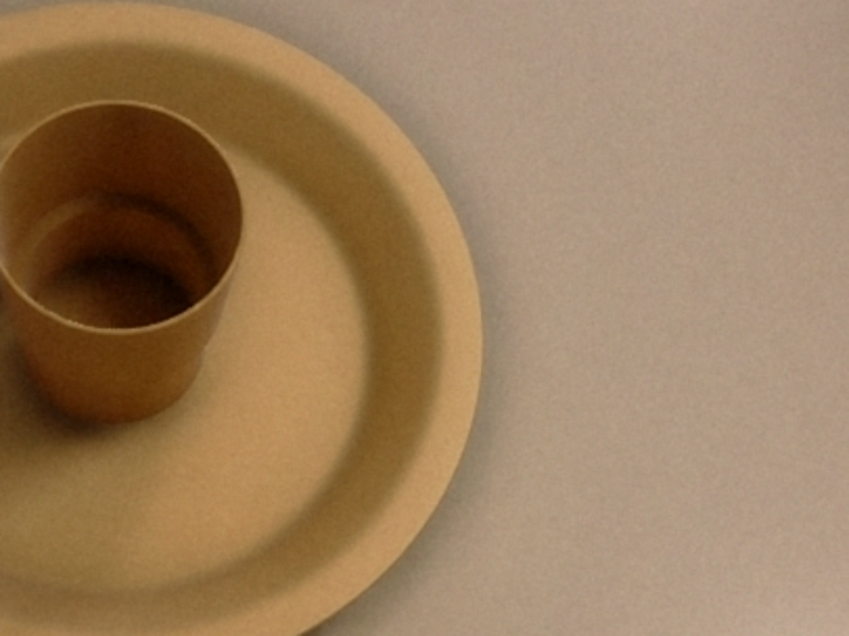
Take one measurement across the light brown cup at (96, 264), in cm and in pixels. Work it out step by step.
Real size ≈ 5.3 cm
Opposite edges: (2, 290), (246, 225)
Size in the image = √((246 - 2)² + (290 - 225)²) = 253 px
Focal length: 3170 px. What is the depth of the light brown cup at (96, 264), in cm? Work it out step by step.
Distance from the camera = focal length × real size / size in the image = 3170 × 5.3 / 253 = 66.4 cm
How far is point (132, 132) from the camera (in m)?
0.683
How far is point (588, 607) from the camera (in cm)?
71.9
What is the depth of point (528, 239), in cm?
75.3
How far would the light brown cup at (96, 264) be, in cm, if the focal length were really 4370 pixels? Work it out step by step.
Distance from the camera = focal length × real size / size in the image = 4370 × 5.3 / 253 = 91.5 cm
